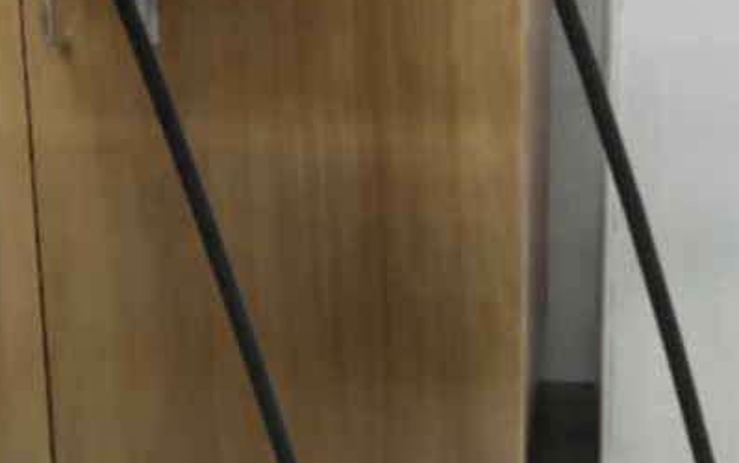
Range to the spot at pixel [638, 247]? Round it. 13in
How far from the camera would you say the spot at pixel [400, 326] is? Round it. 40in
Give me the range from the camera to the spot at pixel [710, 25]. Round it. 29in
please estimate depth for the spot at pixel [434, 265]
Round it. 40in
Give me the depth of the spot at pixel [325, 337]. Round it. 41in
